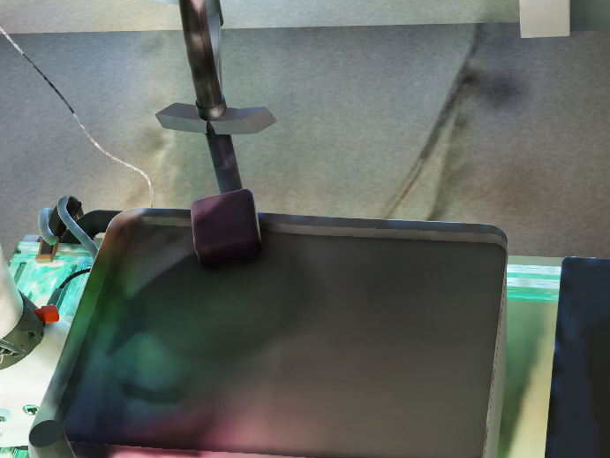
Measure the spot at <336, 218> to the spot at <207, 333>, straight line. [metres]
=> I get 0.22 m.
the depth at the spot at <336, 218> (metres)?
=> Its depth is about 1.64 m.
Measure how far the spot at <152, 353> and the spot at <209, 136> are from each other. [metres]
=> approx 0.31 m
